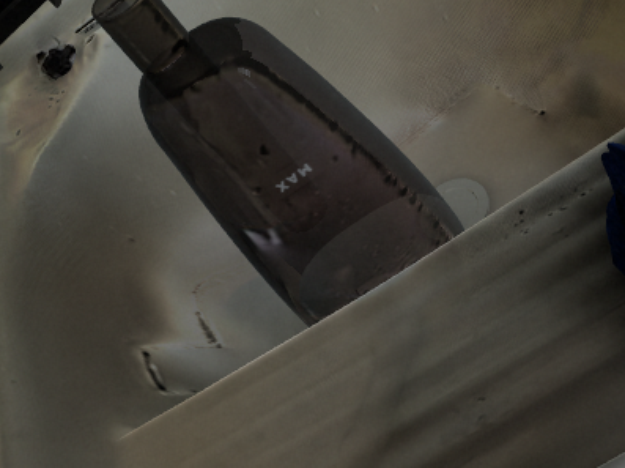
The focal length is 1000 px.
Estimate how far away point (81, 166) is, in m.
0.668
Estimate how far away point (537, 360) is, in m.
0.418
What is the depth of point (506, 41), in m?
0.724
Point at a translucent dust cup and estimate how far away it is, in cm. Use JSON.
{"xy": [257, 142], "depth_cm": 52.7}
